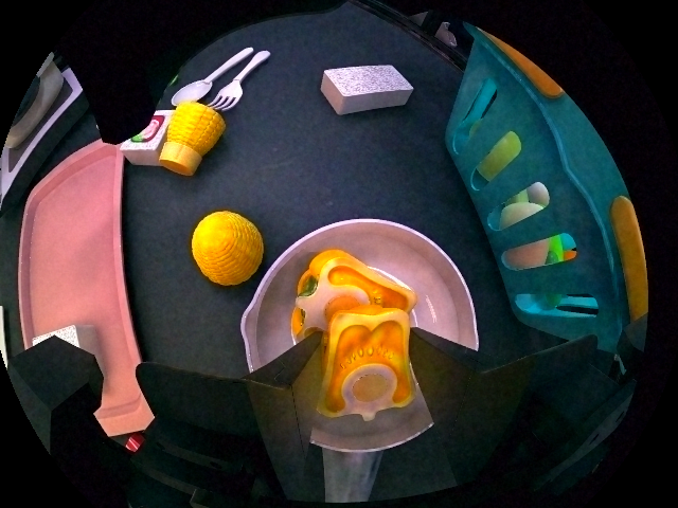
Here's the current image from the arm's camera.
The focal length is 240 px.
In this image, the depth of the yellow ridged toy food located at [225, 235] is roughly 3.8in.
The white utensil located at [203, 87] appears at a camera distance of 6.0in.
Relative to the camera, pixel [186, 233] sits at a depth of 5.0in.
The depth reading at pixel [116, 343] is 3.9in.
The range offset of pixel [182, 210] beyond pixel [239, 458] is 3.9in.
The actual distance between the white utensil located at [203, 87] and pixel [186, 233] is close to 5.4in.
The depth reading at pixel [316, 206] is 5.8in.
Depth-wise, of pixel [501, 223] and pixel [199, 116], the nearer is pixel [199, 116].
